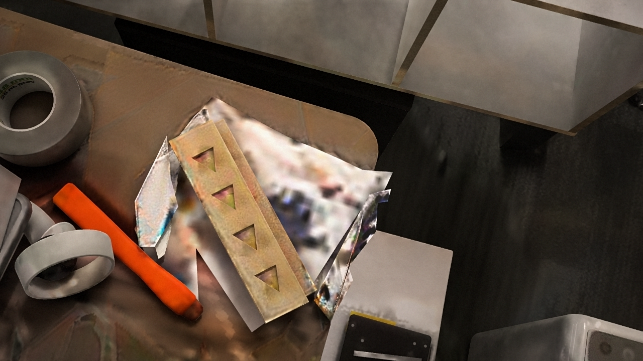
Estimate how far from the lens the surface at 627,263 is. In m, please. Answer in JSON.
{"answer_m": 1.48}
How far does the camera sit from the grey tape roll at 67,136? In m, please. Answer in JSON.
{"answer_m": 0.63}
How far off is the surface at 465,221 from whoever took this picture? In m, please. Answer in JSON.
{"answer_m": 1.47}
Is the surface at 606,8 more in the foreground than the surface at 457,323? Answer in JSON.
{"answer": true}
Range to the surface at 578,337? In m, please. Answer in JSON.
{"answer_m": 0.94}
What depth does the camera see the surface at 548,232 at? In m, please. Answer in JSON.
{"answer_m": 1.48}
